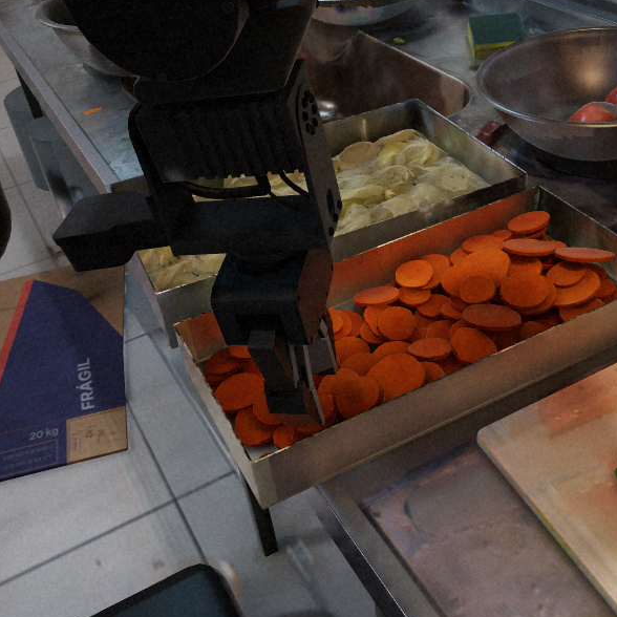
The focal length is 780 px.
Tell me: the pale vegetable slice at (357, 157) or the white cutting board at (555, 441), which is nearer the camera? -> white cutting board
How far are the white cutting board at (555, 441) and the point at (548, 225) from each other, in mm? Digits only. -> 260
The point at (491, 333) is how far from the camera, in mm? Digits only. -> 598
